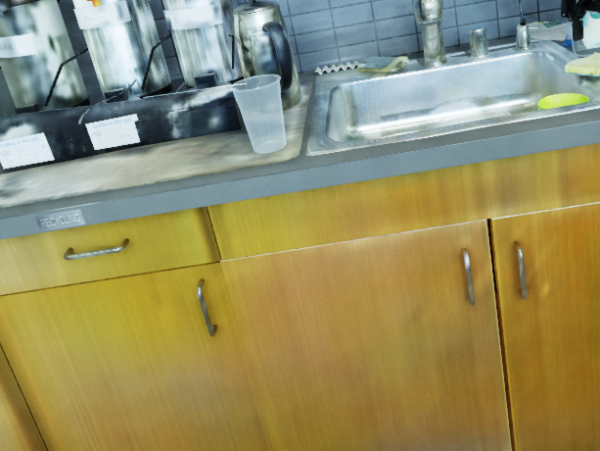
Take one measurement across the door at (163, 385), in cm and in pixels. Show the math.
Real span ≈ 43.5 cm
Edges: (29, 407), (251, 372)
Span in pixels = sqrt((251 - 29)^2 + (407 - 372)^2) = 225 px
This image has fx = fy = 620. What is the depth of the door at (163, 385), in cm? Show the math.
Depth = focal length * real span / span in pixels = 620 * 43.5 / 225 = 119.9 cm
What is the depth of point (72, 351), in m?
1.146
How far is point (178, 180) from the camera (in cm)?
103.9
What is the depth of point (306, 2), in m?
1.501
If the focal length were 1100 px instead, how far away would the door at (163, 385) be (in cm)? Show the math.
Depth = focal length * real span / span in pixels = 1100 * 43.5 / 225 = 212.7 cm
